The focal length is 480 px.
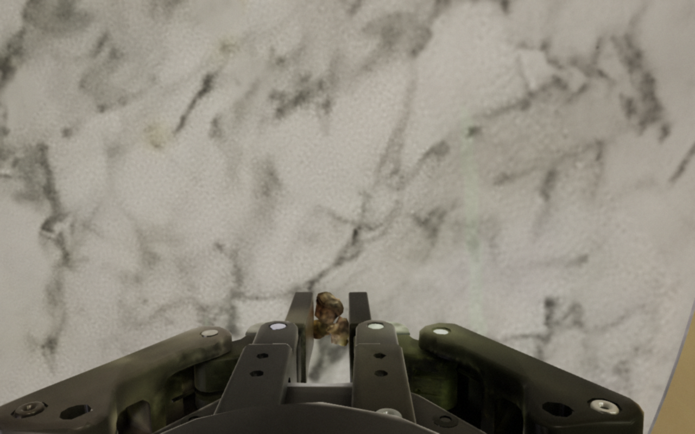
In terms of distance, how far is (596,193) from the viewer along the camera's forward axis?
223 millimetres

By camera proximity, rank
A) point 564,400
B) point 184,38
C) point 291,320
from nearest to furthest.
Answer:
point 564,400 → point 291,320 → point 184,38

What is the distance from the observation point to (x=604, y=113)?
218mm

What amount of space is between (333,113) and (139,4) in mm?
96

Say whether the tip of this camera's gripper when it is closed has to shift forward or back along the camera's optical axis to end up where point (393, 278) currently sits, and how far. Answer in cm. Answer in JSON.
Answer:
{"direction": "forward", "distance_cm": 3.8}

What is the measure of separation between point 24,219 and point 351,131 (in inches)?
6.06

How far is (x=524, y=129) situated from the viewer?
218 millimetres

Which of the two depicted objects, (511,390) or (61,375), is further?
(61,375)

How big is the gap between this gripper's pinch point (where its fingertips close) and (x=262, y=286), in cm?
5.1

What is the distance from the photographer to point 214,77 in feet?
0.70

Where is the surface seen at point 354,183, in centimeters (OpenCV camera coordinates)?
(0.3, -1.5, 22.0)

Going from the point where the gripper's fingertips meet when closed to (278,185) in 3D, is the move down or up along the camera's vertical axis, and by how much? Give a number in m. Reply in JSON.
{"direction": "up", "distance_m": 0.054}

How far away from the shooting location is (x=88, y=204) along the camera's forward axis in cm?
22.0

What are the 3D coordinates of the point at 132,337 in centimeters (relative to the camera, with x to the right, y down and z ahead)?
(-10.1, 5.7, 22.8)

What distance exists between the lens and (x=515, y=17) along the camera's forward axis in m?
0.21

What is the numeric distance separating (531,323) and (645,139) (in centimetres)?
9.9

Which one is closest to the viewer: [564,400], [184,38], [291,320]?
[564,400]

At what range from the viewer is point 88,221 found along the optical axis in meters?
0.22

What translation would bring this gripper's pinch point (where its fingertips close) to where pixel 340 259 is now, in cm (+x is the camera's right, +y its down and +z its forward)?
(0.3, -2.0, 3.6)

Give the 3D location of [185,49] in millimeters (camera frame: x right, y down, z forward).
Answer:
(-71, -73, 212)

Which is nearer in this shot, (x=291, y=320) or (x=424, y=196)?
(x=291, y=320)

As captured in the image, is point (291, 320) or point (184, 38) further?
point (184, 38)

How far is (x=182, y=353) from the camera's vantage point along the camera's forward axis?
125mm

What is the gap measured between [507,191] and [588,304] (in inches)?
2.65

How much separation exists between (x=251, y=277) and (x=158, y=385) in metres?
0.11

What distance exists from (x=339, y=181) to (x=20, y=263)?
15.1cm

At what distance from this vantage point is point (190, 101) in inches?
8.45
